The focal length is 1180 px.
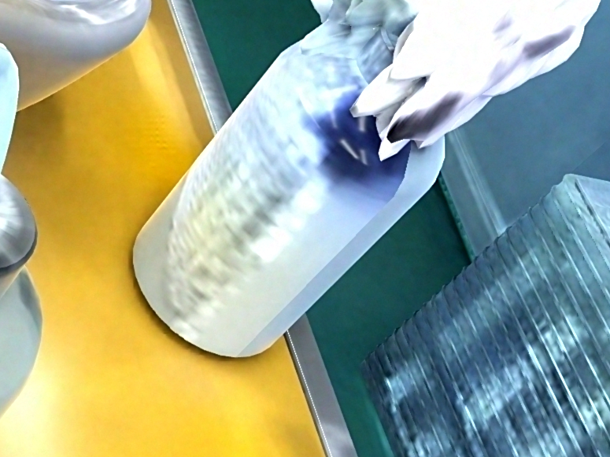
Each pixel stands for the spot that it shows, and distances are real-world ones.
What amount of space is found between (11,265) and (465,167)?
1.766 metres

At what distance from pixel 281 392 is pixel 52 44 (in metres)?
0.147

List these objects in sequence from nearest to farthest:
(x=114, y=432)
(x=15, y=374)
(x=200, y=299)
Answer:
(x=15, y=374) < (x=114, y=432) < (x=200, y=299)

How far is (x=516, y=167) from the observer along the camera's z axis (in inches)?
74.15

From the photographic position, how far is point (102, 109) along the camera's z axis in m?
0.448

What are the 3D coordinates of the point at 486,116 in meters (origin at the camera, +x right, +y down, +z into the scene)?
(0.300, -0.185, 1.958)

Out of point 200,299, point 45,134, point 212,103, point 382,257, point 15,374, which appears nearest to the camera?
point 15,374

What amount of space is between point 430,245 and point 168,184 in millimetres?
1450

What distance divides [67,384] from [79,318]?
2.7 centimetres

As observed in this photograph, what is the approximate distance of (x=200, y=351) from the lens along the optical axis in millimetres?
399

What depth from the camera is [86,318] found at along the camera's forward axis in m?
0.379

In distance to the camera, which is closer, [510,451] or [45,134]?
[45,134]

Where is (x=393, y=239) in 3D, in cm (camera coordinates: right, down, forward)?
(13.6, 1.7, 181.9)

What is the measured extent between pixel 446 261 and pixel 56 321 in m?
1.527

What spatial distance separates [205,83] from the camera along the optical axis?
1.625 ft

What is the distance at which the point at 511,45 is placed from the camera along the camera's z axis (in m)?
0.331

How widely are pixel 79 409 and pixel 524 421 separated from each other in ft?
3.501

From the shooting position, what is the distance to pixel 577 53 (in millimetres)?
1819

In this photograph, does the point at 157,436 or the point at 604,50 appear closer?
the point at 157,436

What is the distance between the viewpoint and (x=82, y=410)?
0.355 metres

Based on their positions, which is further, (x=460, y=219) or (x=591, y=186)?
(x=460, y=219)

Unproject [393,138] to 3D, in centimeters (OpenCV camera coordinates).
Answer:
(2.3, -2.4, 31.1)

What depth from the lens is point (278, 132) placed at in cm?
34.5
